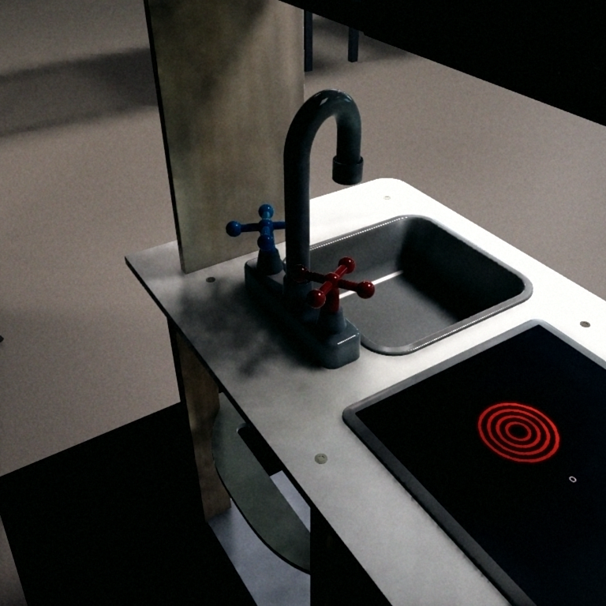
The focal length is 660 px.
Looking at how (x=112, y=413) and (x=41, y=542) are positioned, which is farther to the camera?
(x=112, y=413)

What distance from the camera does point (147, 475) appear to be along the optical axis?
863 millimetres

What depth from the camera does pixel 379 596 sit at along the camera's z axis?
34.0 centimetres

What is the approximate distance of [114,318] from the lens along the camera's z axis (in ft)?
5.98

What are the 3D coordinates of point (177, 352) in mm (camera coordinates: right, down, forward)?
(-118, 46, 619)

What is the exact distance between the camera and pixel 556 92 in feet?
0.62

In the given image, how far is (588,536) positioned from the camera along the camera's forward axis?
14.01 inches

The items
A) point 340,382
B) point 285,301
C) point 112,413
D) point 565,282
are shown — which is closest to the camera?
point 340,382

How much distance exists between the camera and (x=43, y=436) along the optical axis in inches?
58.17

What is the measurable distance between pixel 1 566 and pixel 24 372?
548mm

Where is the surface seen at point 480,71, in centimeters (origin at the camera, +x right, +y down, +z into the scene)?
(5.7, -7.5, 21.2)

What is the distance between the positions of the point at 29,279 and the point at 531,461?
73.02 inches

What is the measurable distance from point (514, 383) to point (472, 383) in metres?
0.03

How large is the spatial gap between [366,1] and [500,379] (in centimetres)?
28.8

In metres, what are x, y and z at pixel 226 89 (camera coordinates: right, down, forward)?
(-0.058, -0.162, 0.499)

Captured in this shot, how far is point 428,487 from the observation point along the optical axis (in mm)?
383

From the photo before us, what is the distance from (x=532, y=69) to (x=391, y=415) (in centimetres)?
27.3

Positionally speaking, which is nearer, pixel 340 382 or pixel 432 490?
pixel 432 490

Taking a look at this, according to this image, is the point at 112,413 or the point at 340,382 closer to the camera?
the point at 340,382

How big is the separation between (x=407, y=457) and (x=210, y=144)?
281 millimetres

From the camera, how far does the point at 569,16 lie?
179mm

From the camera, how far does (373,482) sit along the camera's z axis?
15.35 inches

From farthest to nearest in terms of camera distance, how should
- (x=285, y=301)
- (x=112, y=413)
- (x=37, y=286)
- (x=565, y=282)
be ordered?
(x=37, y=286) → (x=112, y=413) → (x=565, y=282) → (x=285, y=301)
